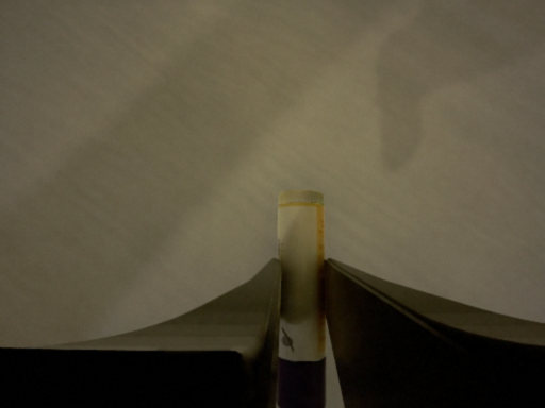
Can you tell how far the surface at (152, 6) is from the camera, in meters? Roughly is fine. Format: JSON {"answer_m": 0.18}
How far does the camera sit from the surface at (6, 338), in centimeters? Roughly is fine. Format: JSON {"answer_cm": 15}
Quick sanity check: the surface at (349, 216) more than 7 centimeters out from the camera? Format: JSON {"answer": true}
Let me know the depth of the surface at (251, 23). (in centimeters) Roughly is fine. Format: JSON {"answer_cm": 19}
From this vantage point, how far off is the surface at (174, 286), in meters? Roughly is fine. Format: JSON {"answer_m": 0.16}
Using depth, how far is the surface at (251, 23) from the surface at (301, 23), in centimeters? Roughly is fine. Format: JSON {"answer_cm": 3}
